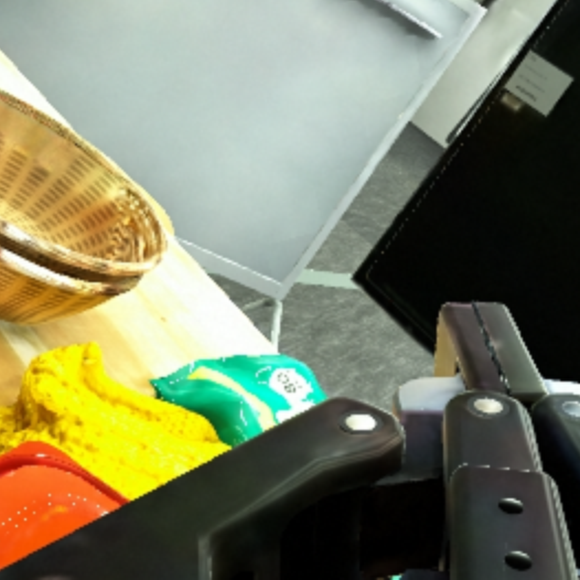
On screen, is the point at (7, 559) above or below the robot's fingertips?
The point at (7, 559) appears below the robot's fingertips in the photo.
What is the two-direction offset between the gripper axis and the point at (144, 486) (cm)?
It's 11.7 cm to the left and 18.3 cm down.
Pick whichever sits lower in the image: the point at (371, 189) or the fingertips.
In the image, the fingertips appear lower than the point at (371, 189).
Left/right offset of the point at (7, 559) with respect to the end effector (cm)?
It comes to 14.0 cm to the left.
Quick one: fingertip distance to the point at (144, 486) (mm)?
I'd put it at 319 mm.
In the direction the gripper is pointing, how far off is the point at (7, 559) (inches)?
The point at (7, 559) is 4.4 in ahead.
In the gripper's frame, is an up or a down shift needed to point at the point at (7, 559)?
The gripper should go down.
